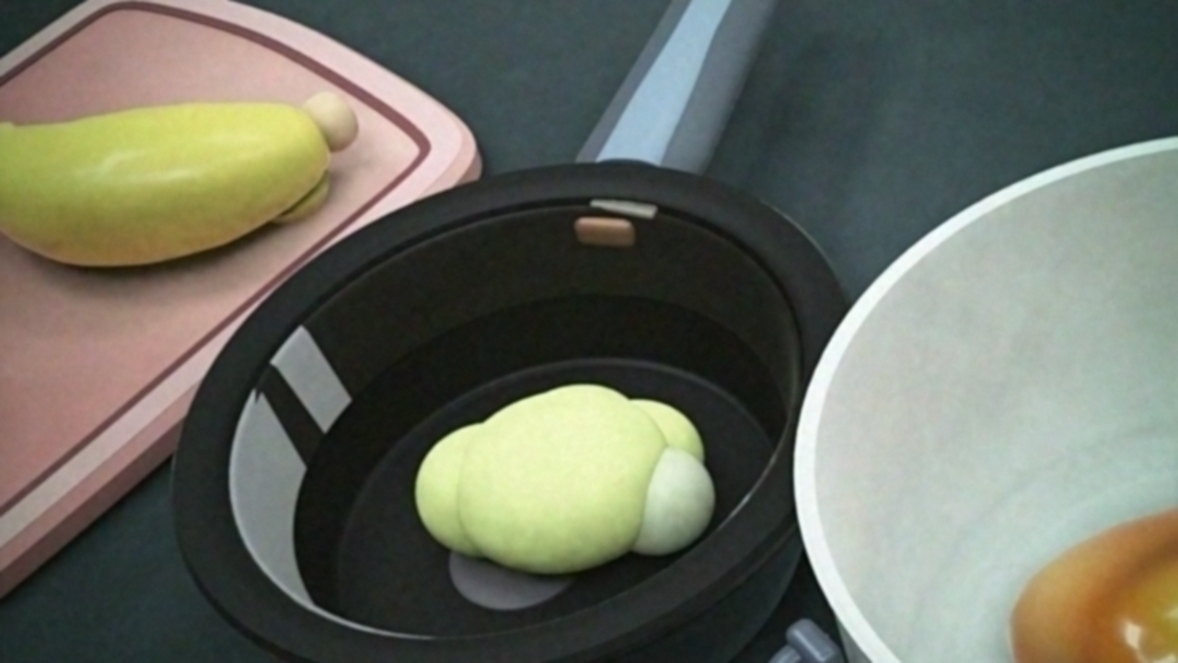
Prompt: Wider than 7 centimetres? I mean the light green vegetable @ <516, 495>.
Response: no

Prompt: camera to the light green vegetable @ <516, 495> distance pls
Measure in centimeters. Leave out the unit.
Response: 30.5

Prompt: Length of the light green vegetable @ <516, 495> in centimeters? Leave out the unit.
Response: 4.8

